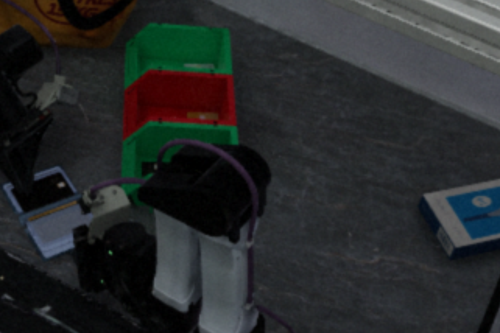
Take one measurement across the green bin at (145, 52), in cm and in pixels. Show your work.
Actual span ~ 18.7 cm
Edges: (124, 57), (230, 43)
Span in the image = sqrt((230 - 124)**2 + (57 - 43)**2) = 107 px
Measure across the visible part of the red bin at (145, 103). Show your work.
Actual span ~ 18.3 cm
Edges: (124, 106), (233, 92)
Span in the image = sqrt((233 - 124)**2 + (106 - 92)**2) = 110 px
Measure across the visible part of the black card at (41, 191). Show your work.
Actual span ~ 8.2 cm
Edges: (17, 201), (66, 183)
Span in the image = sqrt((66 - 17)**2 + (201 - 183)**2) = 52 px
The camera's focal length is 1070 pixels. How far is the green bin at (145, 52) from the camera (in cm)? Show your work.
Distance from the camera = focal length * actual span / span in the image = 1070 * 18.7 / 107 = 187.0 cm
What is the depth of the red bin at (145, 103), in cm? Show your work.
Distance from the camera = focal length * actual span / span in the image = 1070 * 18.3 / 110 = 178.0 cm
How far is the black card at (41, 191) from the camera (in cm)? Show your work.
Distance from the camera = focal length * actual span / span in the image = 1070 * 8.2 / 52 = 168.7 cm
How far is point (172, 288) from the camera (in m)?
1.32
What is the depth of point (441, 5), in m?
0.59
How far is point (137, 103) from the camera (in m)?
1.83
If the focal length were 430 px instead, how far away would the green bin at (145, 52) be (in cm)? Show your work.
Distance from the camera = focal length * actual span / span in the image = 430 * 18.7 / 107 = 75.1 cm
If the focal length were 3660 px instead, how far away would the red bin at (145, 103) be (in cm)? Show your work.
Distance from the camera = focal length * actual span / span in the image = 3660 * 18.3 / 110 = 608.9 cm
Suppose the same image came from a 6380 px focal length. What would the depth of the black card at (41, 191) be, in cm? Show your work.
Distance from the camera = focal length * actual span / span in the image = 6380 * 8.2 / 52 = 1006.1 cm
